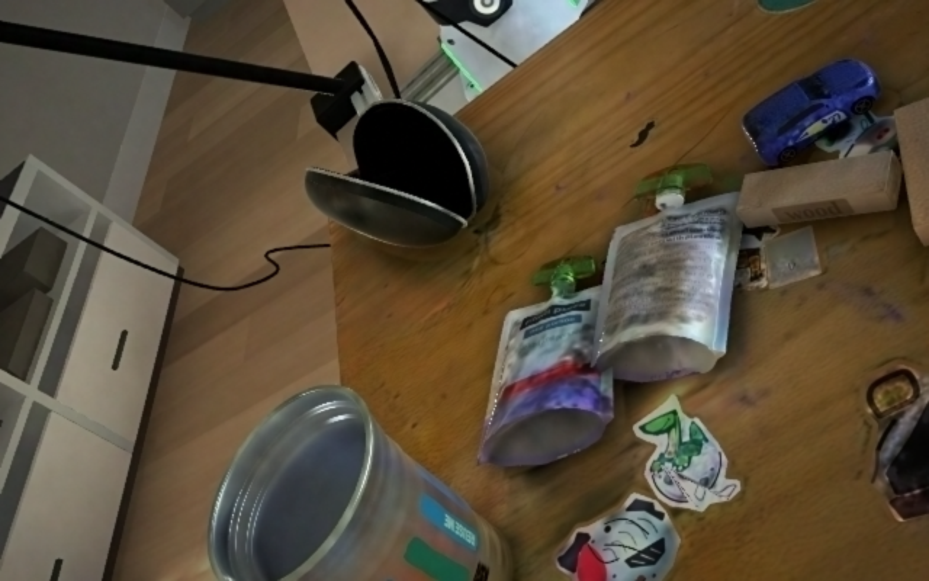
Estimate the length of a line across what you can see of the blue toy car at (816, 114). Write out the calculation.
Real span: about 3.2 cm
Opposite edges: (795, 81), (828, 133)
Span in the image = sqrt((828 - 795)^2 + (133 - 81)^2) = 62 px
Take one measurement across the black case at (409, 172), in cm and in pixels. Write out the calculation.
Real span: about 10.2 cm
Opposite edges: (353, 229), (460, 122)
Span in the image = sqrt((460 - 353)^2 + (229 - 122)^2) = 151 px
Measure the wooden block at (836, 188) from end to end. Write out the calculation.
Real span: about 7.8 cm
Opposite edges: (737, 205), (901, 178)
Span in the image = sqrt((901 - 737)^2 + (205 - 178)^2) = 166 px
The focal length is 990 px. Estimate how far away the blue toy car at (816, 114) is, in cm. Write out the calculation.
Distance = focal length * real span / span in the image = 990 * 3.2 / 62 = 51.1 cm
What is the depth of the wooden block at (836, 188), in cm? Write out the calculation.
Distance = focal length * real span / span in the image = 990 * 7.8 / 166 = 46.5 cm
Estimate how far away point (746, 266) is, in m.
0.499
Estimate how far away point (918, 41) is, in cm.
51.1
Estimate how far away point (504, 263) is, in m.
0.625
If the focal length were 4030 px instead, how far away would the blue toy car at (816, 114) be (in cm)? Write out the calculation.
Distance = focal length * real span / span in the image = 4030 * 3.2 / 62 = 208.0 cm
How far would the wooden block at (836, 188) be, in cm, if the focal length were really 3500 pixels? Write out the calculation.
Distance = focal length * real span / span in the image = 3500 * 7.8 / 166 = 164.5 cm
